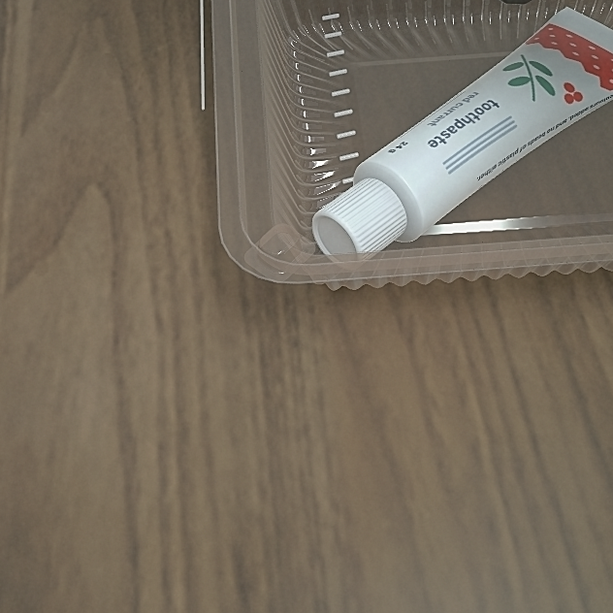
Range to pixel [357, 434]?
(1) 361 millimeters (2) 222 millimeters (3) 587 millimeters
2
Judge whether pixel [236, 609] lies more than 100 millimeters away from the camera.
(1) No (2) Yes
2
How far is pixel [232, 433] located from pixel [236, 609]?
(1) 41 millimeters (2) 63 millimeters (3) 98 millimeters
1
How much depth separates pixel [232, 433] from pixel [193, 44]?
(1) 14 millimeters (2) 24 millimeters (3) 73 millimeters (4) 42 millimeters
3
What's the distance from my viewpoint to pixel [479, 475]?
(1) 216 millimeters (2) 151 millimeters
1
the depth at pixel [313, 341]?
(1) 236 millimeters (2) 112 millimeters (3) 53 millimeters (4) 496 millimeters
1
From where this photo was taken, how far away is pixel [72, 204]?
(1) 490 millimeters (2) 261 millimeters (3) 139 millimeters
2
